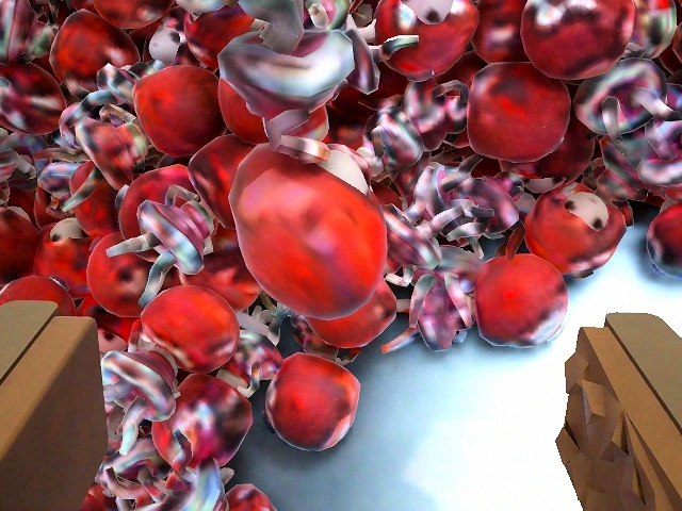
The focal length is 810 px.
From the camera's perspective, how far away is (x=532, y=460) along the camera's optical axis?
0.590ft

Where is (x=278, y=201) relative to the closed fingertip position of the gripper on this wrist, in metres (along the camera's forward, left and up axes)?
(0.020, 0.006, 0.016)

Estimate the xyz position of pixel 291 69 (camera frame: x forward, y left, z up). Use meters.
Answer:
(0.077, 0.005, 0.018)

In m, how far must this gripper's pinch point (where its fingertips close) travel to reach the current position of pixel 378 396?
0.129

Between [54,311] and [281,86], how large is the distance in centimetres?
3.1

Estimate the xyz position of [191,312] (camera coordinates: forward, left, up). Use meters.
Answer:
(0.170, 0.031, -0.012)

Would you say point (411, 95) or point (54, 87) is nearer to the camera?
point (411, 95)

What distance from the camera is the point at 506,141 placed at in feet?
0.532

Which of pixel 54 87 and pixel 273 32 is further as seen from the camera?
pixel 54 87

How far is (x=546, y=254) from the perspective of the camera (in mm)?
181

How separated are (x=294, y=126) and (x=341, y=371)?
4.21 inches

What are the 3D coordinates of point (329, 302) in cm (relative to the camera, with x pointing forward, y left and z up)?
(8.9, 0.1, -0.5)

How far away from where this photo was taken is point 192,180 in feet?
0.550

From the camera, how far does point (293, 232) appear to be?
0.275 feet

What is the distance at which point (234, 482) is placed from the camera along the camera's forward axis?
0.192 meters

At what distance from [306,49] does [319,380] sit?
0.107 m

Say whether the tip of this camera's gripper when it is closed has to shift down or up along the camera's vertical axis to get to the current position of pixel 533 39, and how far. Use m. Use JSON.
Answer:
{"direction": "up", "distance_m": 0.050}

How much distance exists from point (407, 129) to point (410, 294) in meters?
0.048

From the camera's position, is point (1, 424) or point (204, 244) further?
point (204, 244)

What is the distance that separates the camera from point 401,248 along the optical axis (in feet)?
0.552

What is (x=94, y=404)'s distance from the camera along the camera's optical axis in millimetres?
62

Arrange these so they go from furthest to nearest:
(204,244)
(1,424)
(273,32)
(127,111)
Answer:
(127,111) → (204,244) → (273,32) → (1,424)

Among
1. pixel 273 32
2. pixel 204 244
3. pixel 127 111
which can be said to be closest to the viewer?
pixel 273 32

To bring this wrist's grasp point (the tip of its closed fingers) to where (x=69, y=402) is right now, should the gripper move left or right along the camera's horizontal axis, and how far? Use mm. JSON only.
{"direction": "left", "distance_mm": 18}

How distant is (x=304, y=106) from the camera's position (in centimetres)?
8.1

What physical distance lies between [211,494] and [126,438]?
21mm

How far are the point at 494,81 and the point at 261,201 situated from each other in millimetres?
89
